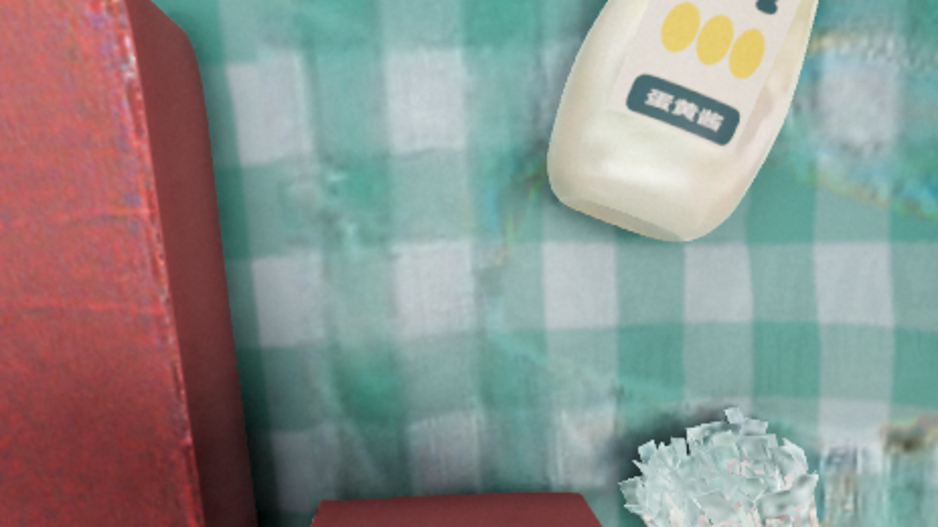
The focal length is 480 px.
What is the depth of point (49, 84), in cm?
13.4
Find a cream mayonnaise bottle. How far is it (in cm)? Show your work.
Pixel: (699, 94)
Opposite edges: (592, 26), (793, 93)
Size in pixels = sqrt((793 - 592)^2 + (93 - 26)^2) = 212 px
Real size: about 6.4 cm
Distance = focal length * real size / size in pixels = 480 * 6.4 / 212 = 14.5 cm
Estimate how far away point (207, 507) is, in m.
0.16
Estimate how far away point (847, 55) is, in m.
0.18
